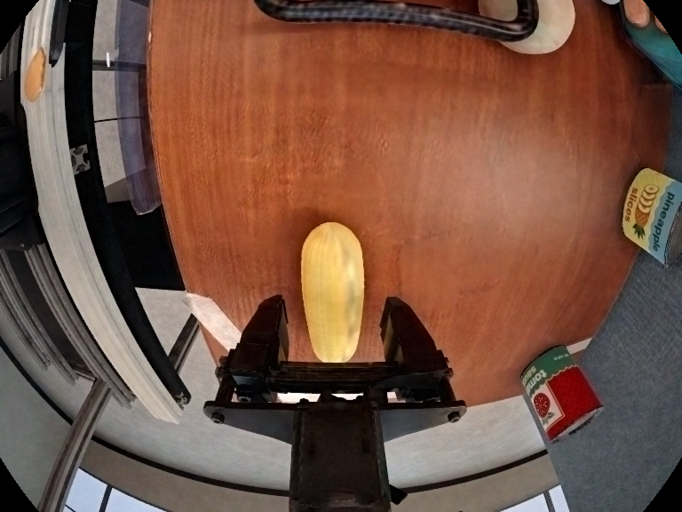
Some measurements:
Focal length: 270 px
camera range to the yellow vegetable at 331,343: 5.4 inches.
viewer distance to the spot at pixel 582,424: 6.1 inches.
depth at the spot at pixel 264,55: 3.7 inches.
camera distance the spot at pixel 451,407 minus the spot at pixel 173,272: -11.3 inches.
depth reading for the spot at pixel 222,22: 3.3 inches.
